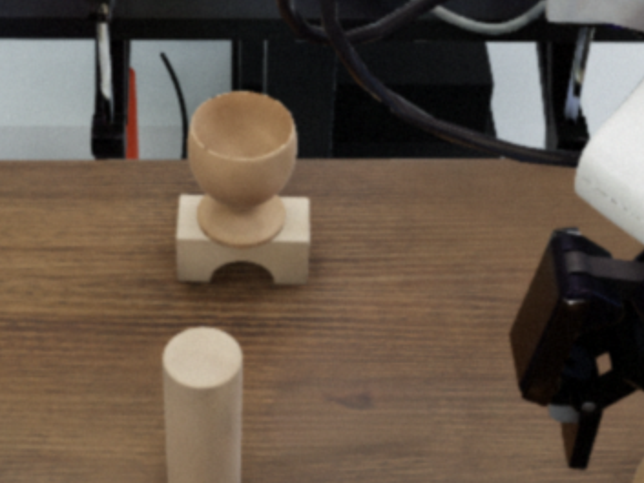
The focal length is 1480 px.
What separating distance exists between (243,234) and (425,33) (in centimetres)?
20.6

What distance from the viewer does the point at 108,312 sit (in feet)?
2.224

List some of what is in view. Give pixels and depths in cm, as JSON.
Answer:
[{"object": "wooden arch block", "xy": [192, 256], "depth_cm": 68.0}, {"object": "wooden egg cup", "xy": [245, 212], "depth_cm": 66.9}, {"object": "wooden cylinder", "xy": [192, 436], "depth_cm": 55.7}]

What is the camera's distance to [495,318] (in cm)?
68.7

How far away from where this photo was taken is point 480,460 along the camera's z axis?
631 millimetres

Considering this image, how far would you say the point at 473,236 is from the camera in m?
0.724

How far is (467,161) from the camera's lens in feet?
2.498

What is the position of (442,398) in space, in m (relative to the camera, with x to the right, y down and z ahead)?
(0.053, 0.069, 0.653)

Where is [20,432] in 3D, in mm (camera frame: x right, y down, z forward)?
(-128, 81, 628)

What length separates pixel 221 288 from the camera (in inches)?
27.22

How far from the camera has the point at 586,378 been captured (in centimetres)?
53.0

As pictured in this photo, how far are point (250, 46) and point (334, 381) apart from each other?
100.6 centimetres

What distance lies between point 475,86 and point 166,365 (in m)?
1.097

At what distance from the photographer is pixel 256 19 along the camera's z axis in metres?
0.801
